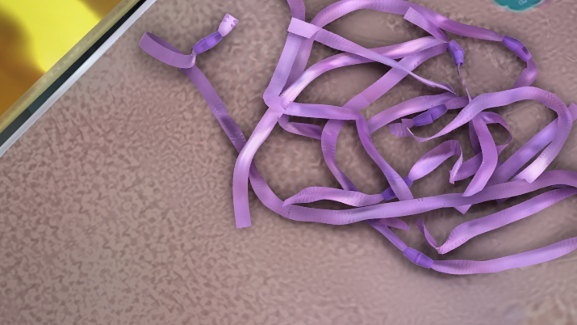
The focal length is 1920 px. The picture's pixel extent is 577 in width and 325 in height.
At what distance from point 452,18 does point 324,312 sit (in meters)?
0.222

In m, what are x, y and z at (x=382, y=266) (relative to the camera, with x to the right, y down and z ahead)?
(0.063, 0.069, 1.285)

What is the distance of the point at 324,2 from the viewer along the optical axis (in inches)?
52.33

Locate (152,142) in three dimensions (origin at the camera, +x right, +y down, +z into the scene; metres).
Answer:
(-0.092, -0.013, 1.309)

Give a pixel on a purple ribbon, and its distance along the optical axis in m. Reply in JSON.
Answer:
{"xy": [382, 222], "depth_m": 1.288}

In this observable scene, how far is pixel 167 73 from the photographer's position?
132.0 centimetres

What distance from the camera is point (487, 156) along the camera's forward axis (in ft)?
4.198

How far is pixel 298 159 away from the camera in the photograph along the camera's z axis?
1.303 meters

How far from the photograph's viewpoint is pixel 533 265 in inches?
50.48

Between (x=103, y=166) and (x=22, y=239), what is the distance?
0.073 m

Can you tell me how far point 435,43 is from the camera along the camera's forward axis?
4.293 ft

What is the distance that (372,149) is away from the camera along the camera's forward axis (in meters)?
1.293

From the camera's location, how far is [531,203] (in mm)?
1288

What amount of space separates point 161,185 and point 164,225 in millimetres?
28

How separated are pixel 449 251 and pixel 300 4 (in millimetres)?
199
